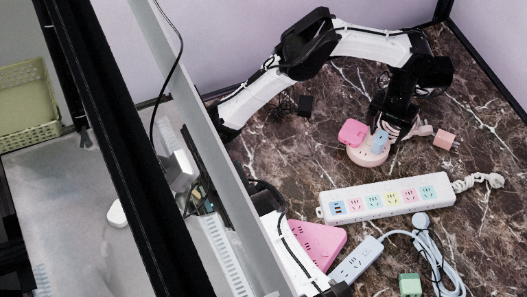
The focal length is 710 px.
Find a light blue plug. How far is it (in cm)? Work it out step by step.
Position in the image: (377, 148)
Opposite edges: (373, 153), (384, 131)
Apparent size = sqrt((384 - 373)**2 + (153 - 131)**2) = 25 px
Actual size ~ 5.7 cm
Distance from the camera = focal length * actual size / apparent size = 710 * 5.7 / 25 = 161.9 cm
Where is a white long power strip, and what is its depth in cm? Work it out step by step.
Position in the image: (371, 203)
Opposite edges: (315, 210), (504, 179)
Apparent size = sqrt((504 - 315)**2 + (210 - 179)**2) = 192 px
Actual size ~ 44.2 cm
Distance from the camera = focal length * actual size / apparent size = 710 * 44.2 / 192 = 163.4 cm
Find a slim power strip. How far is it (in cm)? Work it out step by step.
Position in the image: (365, 250)
Opposite edges: (351, 253), (366, 268)
Apparent size = sqrt((366 - 351)**2 + (268 - 253)**2) = 21 px
Actual size ~ 4.5 cm
Distance from the camera = focal length * actual size / apparent size = 710 * 4.5 / 21 = 152.1 cm
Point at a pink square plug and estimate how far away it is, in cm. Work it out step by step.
Position in the image: (353, 128)
Opposite edges: (341, 127), (364, 138)
Apparent size = sqrt((364 - 341)**2 + (138 - 127)**2) = 25 px
Actual size ~ 5.9 cm
Distance from the camera = focal length * actual size / apparent size = 710 * 5.9 / 25 = 167.6 cm
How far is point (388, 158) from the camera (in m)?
1.682
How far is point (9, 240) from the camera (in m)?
1.529
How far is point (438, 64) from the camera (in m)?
1.506
